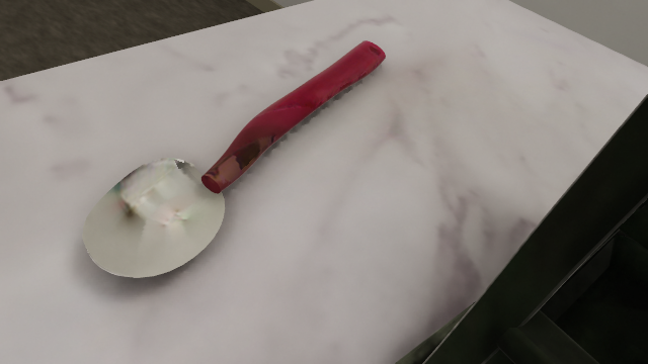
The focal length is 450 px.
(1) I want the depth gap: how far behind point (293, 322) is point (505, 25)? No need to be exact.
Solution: 0.31 m
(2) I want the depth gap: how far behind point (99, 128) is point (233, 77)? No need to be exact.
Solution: 0.06 m
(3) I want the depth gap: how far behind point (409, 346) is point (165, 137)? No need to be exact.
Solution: 0.06 m
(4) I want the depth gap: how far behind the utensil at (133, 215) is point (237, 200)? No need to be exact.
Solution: 0.03 m
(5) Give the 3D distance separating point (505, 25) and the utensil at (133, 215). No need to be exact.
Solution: 0.45 m
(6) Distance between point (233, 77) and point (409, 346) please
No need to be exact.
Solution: 0.20 m
